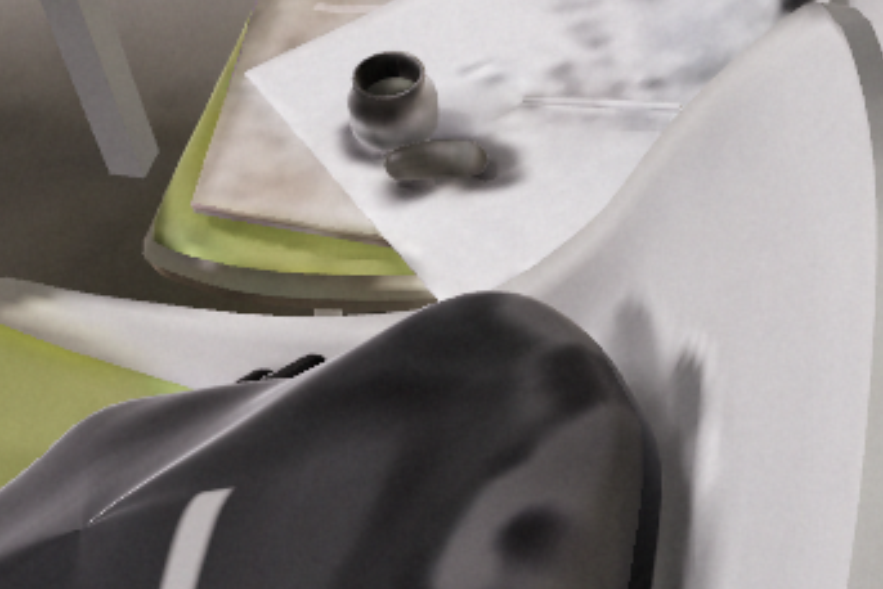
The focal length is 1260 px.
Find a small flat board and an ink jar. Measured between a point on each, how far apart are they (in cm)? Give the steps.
Small flat board: at (250, 160), depth: about 88.0 cm
Ink jar: at (387, 106), depth: about 83.0 cm
Difference in the image plane: about 10.0 cm
Depth difference = 88.0 - 83.0 = 5.0 cm
Straight-line distance = sqrt(difference in the image plane^2 + depth difference^2) = sqrt(10.0^2 + 5.0^2) = 11.2 cm
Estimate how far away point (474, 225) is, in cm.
79.2
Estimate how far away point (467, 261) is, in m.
0.768
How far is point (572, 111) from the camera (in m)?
0.861
